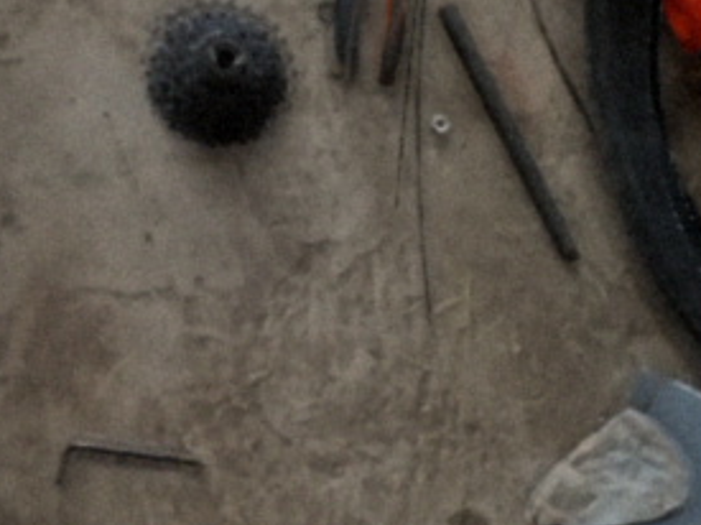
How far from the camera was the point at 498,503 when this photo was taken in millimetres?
885

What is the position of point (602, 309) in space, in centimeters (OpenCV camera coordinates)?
(20.3, 3.8, 91.3)

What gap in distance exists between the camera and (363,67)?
0.891 m

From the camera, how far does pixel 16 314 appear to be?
830mm

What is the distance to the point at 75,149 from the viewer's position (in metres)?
0.846

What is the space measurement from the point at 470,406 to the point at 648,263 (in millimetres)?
180

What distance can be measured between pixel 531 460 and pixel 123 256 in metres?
0.346

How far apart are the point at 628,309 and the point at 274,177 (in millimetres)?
304

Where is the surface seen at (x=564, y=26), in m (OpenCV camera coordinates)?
(0.176, -0.194, 0.926)

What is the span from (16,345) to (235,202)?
182mm

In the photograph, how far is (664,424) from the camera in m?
0.903

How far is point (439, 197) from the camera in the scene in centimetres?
89.5

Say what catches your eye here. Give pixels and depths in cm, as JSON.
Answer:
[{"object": "black sprocket cassette", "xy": [223, 59], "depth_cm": 83.0}, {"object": "dark bar", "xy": [503, 126], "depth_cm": 89.3}]

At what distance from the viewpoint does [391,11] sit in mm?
886

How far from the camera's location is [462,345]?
889mm
